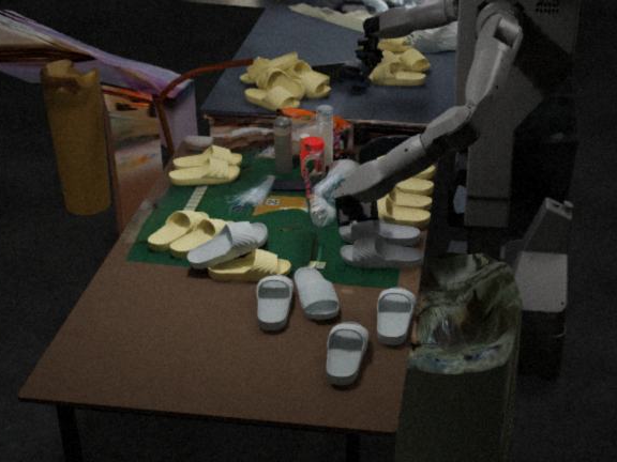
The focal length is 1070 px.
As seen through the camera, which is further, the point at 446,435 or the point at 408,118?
the point at 408,118

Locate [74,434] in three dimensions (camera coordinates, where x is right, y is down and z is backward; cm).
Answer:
(-64.3, 56.1, -294.0)

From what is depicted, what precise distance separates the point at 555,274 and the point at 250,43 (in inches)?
72.82

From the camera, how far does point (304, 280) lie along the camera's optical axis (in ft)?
10.692

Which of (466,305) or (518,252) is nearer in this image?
(466,305)

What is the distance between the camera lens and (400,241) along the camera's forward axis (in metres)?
3.457

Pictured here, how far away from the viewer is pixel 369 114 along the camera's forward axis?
4.142m

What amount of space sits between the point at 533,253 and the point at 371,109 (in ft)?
2.815

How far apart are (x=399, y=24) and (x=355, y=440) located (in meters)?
2.000

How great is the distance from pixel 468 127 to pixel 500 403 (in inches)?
32.44

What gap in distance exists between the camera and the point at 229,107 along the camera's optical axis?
423.1 centimetres

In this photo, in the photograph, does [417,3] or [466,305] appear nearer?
[466,305]

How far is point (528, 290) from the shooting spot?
383.9cm

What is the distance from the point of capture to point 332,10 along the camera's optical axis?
5079mm

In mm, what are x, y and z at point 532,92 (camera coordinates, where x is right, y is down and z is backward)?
(751, -464, -3557)

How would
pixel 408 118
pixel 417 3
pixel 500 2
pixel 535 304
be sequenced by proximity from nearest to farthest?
pixel 500 2 < pixel 535 304 < pixel 408 118 < pixel 417 3

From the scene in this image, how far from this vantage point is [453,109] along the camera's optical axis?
3.084 meters

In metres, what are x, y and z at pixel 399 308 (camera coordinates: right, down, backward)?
(0.265, 0.228, -3.122)

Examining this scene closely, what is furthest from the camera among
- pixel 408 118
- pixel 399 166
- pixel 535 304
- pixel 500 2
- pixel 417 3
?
pixel 417 3

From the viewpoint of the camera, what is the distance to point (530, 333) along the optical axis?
3847 mm

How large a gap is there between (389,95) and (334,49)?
0.584 metres

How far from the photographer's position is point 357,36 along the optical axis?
4925mm

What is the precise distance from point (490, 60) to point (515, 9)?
318 mm
